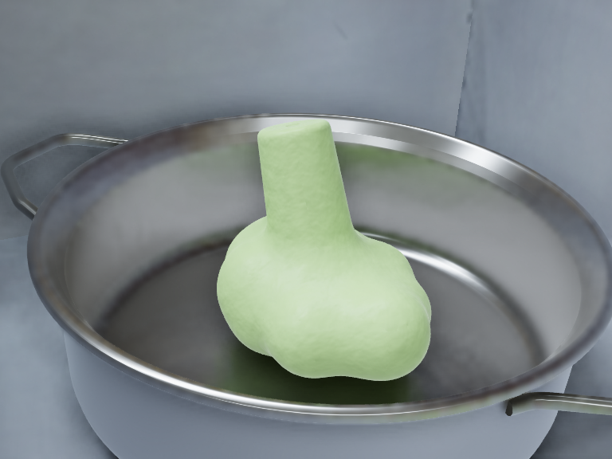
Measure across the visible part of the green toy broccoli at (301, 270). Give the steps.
True size ≈ 2.8 cm
Endpoints: (223, 315), (363, 235)
Size in pixels = √((363 − 223)² + (315 − 235)²) = 161 px
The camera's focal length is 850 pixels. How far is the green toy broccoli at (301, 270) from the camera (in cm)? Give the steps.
Distance from the camera = focal length × true size / size in pixels = 850 × 2.8 / 161 = 14.8 cm
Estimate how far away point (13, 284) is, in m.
0.171
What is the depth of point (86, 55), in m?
0.176
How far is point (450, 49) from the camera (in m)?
0.218
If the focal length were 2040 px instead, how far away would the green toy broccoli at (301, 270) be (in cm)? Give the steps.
Distance from the camera = focal length × true size / size in pixels = 2040 × 2.8 / 161 = 35.5 cm
